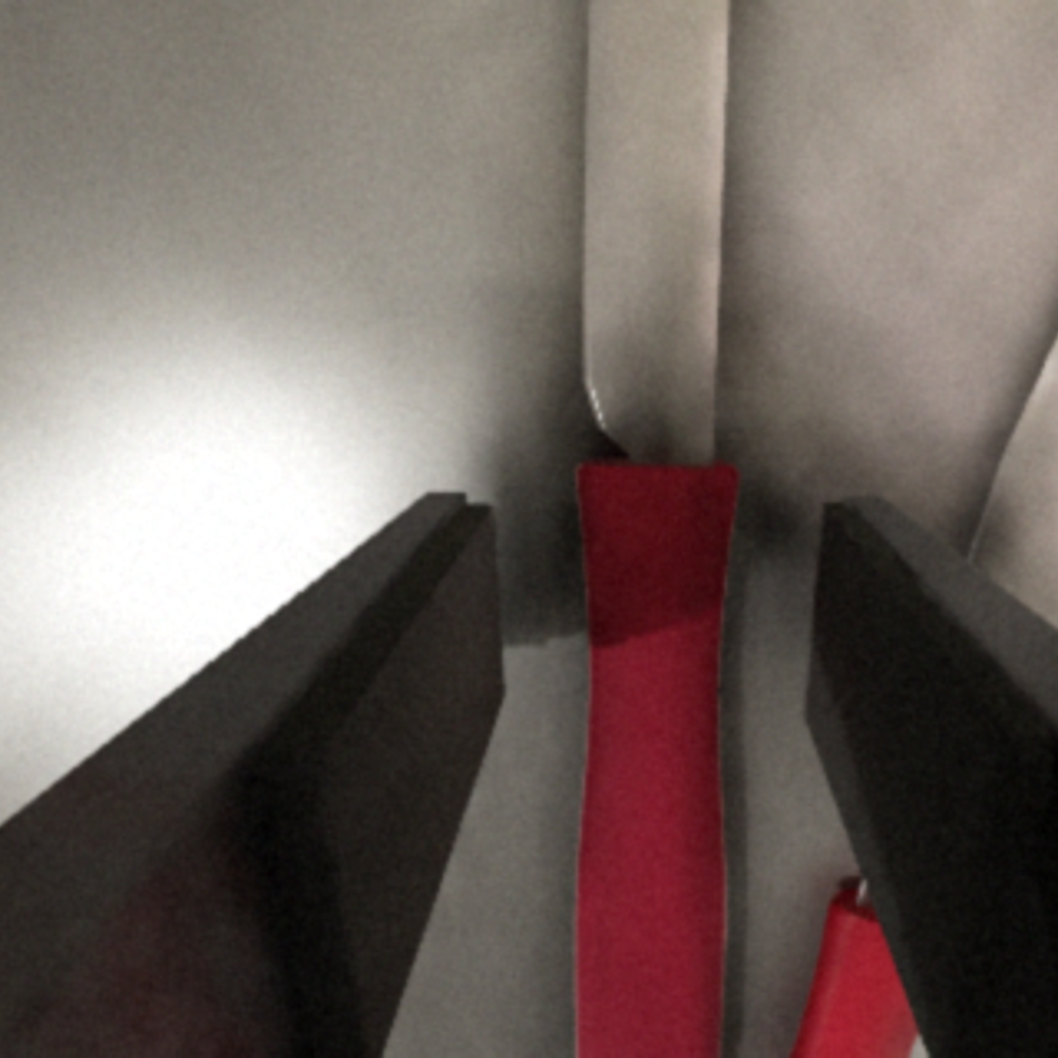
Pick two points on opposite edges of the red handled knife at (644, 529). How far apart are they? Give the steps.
Real size ≈ 1.7 cm
Opposite edges: (581, 529), (733, 529)
Apparent size = 733 − 581 = 152 px
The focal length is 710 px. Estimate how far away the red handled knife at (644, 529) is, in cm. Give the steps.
Distance = focal length × real size / apparent size = 710 × 1.7 / 152 = 7.9 cm
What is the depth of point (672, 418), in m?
0.076
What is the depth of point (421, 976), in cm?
10.2
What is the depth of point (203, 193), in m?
0.074
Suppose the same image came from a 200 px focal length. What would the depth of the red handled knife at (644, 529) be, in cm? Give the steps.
Distance = focal length × real size / apparent size = 200 × 1.7 / 152 = 2.2 cm
